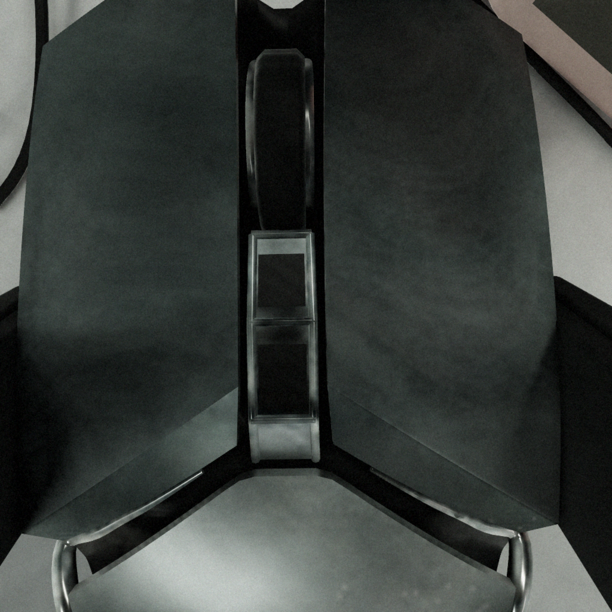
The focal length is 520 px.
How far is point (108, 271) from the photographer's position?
0.192 feet

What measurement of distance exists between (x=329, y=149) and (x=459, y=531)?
5.3 cm

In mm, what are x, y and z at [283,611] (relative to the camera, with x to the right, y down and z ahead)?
(-2, 34, 57)

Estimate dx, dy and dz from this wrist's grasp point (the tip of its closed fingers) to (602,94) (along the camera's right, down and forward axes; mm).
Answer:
(74, -59, 50)

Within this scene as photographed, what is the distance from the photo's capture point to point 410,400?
55 millimetres

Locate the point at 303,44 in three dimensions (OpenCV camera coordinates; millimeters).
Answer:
(0, -34, 67)

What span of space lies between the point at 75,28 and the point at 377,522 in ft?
0.224

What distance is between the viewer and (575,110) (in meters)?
0.134

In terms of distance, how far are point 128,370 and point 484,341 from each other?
0.040m

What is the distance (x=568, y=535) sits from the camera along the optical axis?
2.24 inches

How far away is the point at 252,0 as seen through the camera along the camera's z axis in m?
0.067

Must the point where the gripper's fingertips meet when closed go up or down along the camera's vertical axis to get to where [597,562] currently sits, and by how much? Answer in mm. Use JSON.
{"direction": "down", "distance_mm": 18}

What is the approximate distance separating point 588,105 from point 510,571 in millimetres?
118

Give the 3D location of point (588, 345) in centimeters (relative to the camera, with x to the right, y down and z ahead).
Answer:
(2.9, 0.4, 5.3)

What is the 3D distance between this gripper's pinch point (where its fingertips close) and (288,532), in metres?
0.026

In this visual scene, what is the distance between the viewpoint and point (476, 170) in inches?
2.37

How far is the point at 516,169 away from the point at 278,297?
0.032 metres

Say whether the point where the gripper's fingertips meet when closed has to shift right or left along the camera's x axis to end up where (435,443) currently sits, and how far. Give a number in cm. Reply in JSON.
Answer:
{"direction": "right", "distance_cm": 1.6}

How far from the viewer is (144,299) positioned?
0.186 feet

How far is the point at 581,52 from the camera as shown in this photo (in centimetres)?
11.8

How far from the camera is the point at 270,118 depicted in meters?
0.052
